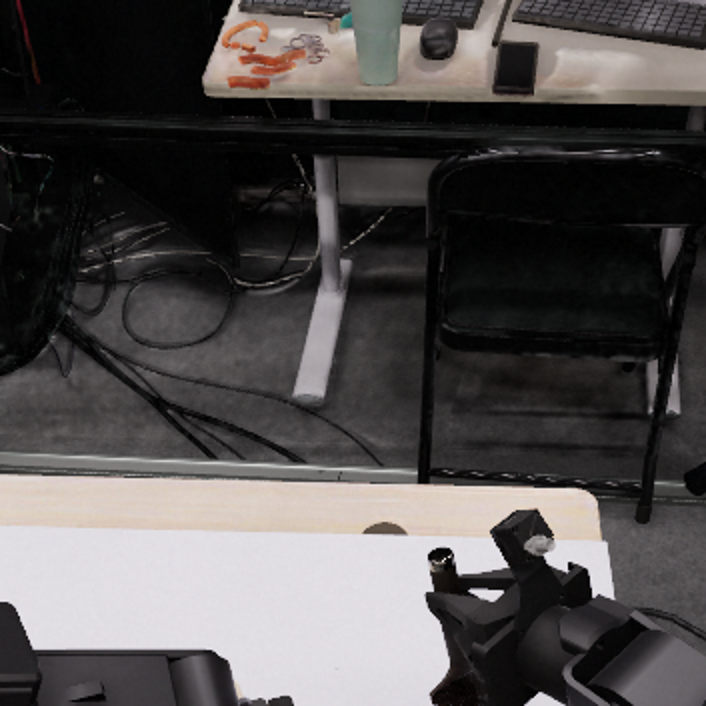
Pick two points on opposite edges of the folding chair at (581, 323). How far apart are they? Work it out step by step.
Real size: about 44.0 cm
Endpoints: (426, 296), (679, 341)
Apparent size = sqrt((679 - 426)^2 + (341 - 296)^2) = 257 px
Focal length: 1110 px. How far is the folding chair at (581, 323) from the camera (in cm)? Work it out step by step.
Depth = focal length * real size / apparent size = 1110 * 44.0 / 257 = 190.0 cm
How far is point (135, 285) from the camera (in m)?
2.642
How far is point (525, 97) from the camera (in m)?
1.731
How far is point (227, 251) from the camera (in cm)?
267.1
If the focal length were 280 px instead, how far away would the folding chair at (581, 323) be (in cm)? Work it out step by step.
Depth = focal length * real size / apparent size = 280 * 44.0 / 257 = 47.9 cm
